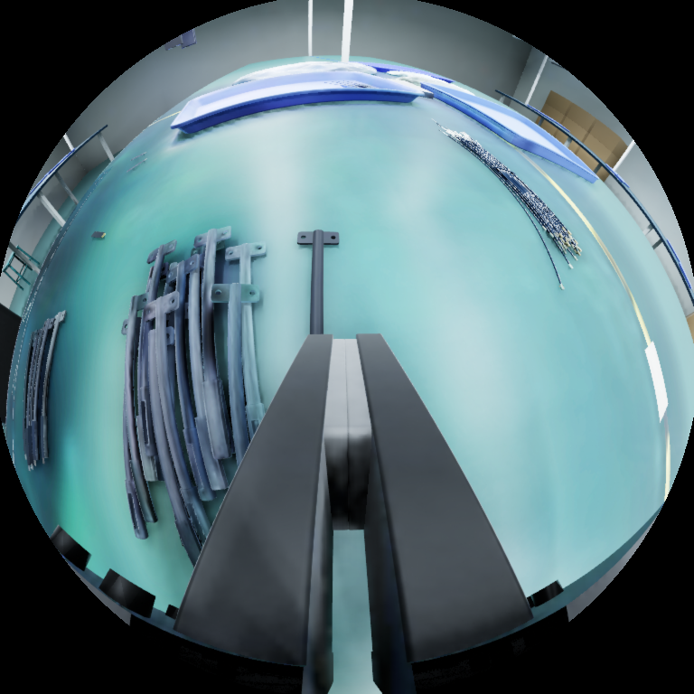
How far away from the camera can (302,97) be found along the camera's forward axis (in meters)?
0.17

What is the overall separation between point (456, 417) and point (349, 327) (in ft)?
0.16

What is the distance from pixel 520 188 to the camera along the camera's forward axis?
0.14m

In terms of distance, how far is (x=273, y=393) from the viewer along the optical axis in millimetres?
76

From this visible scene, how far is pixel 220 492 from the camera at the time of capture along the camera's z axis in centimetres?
6.3

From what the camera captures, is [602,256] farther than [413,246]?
Yes

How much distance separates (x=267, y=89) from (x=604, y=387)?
590 mm

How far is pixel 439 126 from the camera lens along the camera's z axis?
0.18 m

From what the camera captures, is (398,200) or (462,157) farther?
(462,157)

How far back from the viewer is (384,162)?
0.428 feet

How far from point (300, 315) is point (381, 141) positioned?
0.559 feet

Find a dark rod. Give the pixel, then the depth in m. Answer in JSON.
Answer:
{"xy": [315, 312], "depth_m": 0.083}

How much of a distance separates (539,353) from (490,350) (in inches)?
1.19

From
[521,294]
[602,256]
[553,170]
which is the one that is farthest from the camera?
[553,170]

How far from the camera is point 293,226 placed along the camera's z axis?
0.337ft

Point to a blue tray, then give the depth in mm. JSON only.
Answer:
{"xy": [220, 109], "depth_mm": 145}

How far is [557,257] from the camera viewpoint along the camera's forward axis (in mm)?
113

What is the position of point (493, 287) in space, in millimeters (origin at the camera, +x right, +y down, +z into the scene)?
(68, -28, 97)

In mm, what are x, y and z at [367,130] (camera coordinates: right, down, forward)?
(18, -190, 154)
